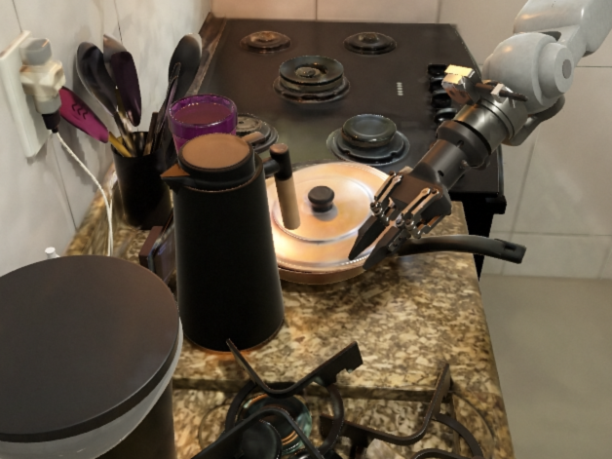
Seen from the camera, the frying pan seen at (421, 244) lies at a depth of 94.0 cm.
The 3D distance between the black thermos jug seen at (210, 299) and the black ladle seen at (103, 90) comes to 38.6 cm.
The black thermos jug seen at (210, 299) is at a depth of 80.5 cm.
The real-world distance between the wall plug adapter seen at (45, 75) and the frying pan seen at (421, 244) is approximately 52.8 cm.
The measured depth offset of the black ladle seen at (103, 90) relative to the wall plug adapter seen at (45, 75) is 23.0 cm.
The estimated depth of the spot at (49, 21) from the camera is 85.4 cm.
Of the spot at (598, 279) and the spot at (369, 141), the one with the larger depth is the spot at (598, 279).
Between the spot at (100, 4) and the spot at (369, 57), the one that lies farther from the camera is the spot at (369, 57).
